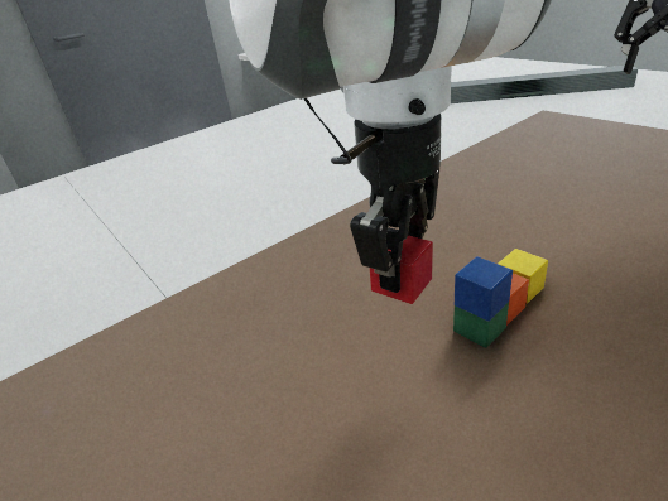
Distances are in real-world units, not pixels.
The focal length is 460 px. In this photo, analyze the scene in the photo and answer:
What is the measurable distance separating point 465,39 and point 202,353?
530 mm

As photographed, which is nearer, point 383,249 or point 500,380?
point 383,249

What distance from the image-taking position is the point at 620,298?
0.634 metres

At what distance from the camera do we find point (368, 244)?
0.402 meters

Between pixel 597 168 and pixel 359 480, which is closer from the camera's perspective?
pixel 359 480

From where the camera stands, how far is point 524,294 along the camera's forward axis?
0.618 metres

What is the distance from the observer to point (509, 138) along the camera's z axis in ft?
3.777

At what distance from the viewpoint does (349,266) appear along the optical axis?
0.768 metres

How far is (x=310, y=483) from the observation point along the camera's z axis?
0.464 m

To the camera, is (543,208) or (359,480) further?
(543,208)

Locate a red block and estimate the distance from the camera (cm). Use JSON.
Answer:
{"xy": [422, 259], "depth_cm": 46.1}

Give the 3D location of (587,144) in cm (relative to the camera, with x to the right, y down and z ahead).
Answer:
(58.7, -24.6, 106.6)

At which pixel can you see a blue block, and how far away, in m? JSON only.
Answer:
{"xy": [484, 279], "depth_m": 0.544}

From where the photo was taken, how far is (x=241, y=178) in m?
1.139

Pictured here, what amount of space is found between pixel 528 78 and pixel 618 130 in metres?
0.374

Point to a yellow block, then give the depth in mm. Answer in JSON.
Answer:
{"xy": [524, 266], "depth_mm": 635}

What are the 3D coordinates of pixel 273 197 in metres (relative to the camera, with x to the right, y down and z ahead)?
(-0.137, -0.119, 1.028)

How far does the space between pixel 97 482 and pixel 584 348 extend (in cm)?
57.9

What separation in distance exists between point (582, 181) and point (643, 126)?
353mm

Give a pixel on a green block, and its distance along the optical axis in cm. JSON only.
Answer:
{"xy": [481, 328], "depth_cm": 57.4}

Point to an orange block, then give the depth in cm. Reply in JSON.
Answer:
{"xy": [513, 312], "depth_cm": 61.2}

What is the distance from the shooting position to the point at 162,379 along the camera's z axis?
1.983 feet
